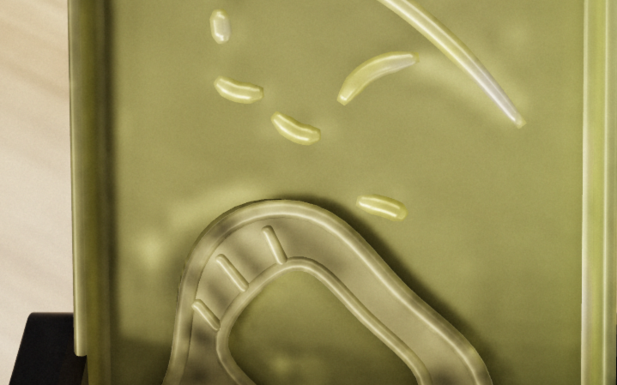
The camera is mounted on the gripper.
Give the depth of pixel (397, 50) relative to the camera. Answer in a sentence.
Its depth is about 110 mm.
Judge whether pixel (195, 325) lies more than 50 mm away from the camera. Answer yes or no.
yes
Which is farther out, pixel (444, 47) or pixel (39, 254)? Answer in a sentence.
Pixel (39, 254) is the more distant one.
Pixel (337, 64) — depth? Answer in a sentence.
I'd estimate 111 mm.
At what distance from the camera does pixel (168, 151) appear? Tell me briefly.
About 114 mm from the camera.
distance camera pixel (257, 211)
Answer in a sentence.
I'd estimate 111 mm.
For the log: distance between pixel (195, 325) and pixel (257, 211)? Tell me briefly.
Around 14 mm.
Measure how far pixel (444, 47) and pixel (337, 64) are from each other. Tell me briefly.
Somewhere around 11 mm.
